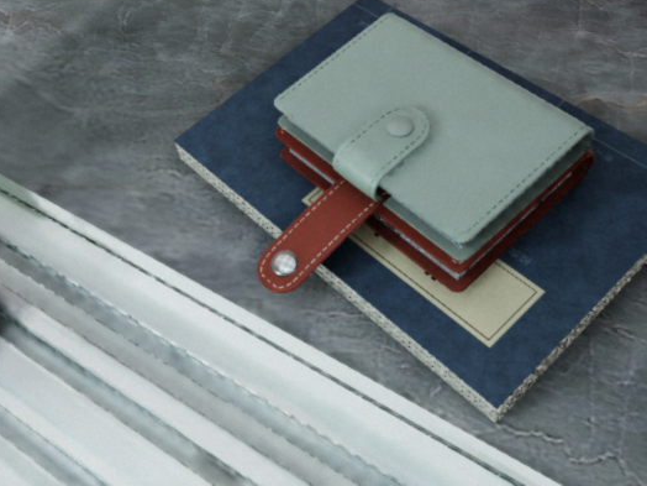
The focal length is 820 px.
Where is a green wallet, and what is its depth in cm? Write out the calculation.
Pixel: (434, 108)
Edge pixels: (332, 54), (532, 200)
Size in the image = √((532 - 332)² + (200 - 54)²) = 248 px
Physical size ≈ 10.2 cm
Distance = focal length × physical size / size in the image = 820 × 10.2 / 248 = 33.7 cm
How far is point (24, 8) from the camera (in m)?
0.480
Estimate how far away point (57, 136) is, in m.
0.411
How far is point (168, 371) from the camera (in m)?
0.345
